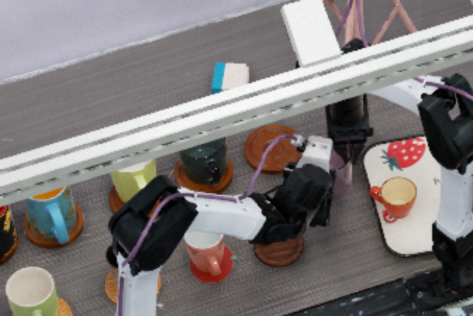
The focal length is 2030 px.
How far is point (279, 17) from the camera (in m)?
3.94
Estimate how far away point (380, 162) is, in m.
3.71
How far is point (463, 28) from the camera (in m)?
2.58
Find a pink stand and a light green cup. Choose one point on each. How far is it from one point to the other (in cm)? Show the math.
Pink stand: at (396, 3), depth: about 374.5 cm
Light green cup: at (27, 287), depth: about 348.9 cm
Offset across the image: about 81.9 cm
Depth offset = 374.5 - 348.9 = 25.6 cm
Straight-line distance = sqrt(offset across the image^2 + depth offset^2) = sqrt(81.9^2 + 25.6^2) = 85.8 cm
